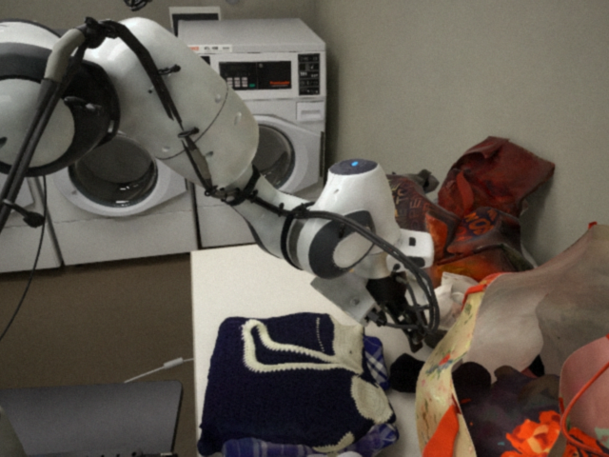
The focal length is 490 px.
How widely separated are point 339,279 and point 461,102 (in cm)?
81.2

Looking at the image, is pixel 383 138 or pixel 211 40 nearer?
pixel 383 138

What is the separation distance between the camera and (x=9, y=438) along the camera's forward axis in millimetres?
615

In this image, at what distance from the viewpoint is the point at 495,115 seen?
119.1cm

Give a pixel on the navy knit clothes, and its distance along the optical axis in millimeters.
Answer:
[308,387], 775 millimeters

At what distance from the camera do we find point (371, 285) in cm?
76.3

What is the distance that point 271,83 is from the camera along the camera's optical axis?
2.373m

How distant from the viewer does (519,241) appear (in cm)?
90.3

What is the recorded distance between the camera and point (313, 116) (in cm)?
248.3

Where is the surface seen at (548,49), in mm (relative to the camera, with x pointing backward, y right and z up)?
(-986, 498, 366)

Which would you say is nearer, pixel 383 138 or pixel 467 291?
pixel 467 291

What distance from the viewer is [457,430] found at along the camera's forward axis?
1.778 ft

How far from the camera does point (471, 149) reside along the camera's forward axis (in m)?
1.169

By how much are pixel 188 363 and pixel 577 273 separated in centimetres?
177.1

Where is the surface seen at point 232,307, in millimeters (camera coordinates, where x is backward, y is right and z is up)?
(-1084, -157, -173)

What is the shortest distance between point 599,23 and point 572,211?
0.348 m

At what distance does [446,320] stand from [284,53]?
5.831 feet

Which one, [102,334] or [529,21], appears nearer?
[529,21]

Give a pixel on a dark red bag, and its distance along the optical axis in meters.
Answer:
(500, 160), 1.105 meters
